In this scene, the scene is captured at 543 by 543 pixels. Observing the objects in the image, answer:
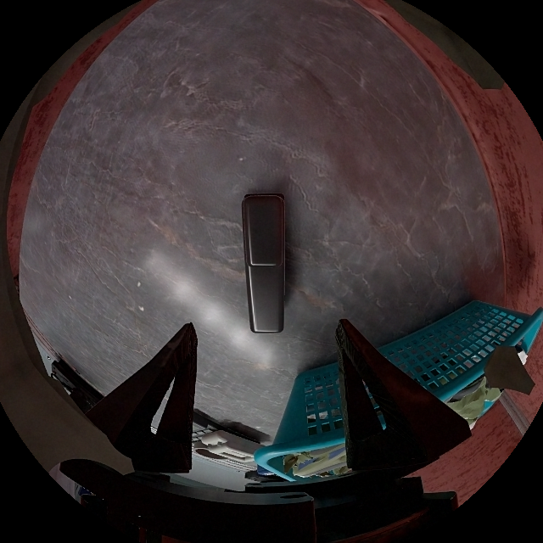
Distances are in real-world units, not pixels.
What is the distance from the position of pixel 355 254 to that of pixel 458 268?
14.5cm

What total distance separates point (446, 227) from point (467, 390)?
172 millimetres

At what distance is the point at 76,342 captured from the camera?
0.716ft

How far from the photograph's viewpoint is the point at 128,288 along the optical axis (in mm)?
178

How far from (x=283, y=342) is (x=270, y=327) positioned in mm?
59

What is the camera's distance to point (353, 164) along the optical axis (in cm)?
13.7

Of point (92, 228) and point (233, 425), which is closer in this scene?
point (92, 228)

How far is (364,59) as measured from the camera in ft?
0.316

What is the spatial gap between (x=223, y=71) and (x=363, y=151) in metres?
0.129

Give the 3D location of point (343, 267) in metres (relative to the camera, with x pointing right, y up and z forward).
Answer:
(0.061, 0.003, 0.170)

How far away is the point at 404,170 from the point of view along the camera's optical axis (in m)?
0.135

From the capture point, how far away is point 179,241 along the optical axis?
160 millimetres

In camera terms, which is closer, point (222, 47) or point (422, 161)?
point (222, 47)

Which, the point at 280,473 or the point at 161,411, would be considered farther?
the point at 161,411

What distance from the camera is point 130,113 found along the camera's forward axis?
11.3 centimetres

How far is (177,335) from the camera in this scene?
8.6 centimetres

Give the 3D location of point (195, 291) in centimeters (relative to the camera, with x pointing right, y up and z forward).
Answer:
(-6.8, -1.8, 17.8)
